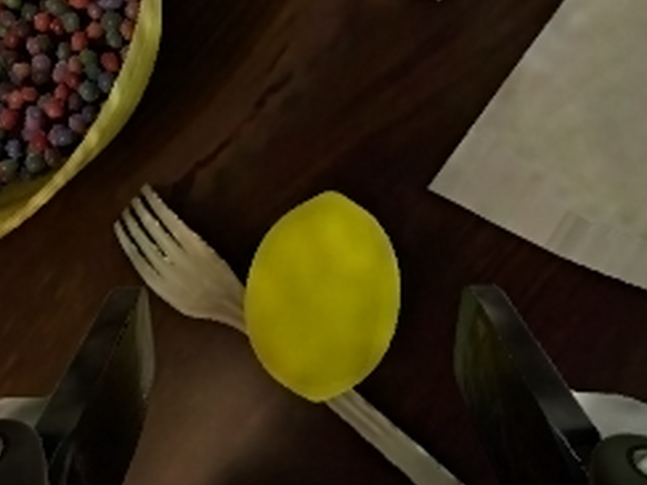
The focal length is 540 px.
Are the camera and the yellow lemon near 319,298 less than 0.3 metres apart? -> Yep
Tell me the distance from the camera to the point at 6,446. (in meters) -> 0.061
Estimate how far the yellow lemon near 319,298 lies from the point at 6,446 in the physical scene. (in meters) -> 0.089
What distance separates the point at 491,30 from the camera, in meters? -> 0.176
